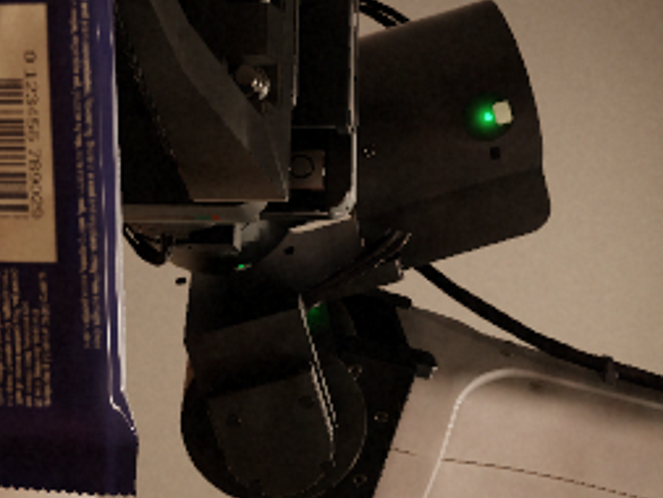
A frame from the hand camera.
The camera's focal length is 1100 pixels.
point (638, 488)/point (315, 27) closer to camera: point (315, 27)
point (496, 111)/point (569, 357) closer to camera: point (496, 111)
point (381, 247)/point (56, 124) closer to camera: point (56, 124)
lens-to-point (273, 234) distance: 13.6 in
